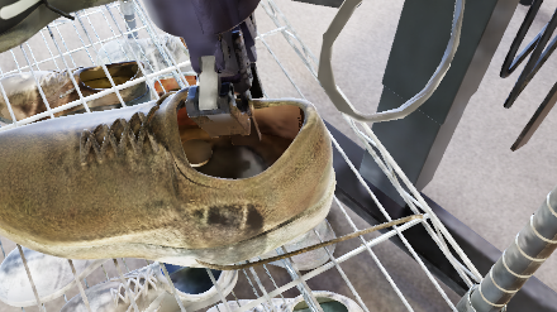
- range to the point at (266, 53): 1409 mm
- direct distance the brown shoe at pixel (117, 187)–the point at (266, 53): 981 mm
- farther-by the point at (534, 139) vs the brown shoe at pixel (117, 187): 854 mm
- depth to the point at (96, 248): 486 mm
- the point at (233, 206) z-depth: 458 mm
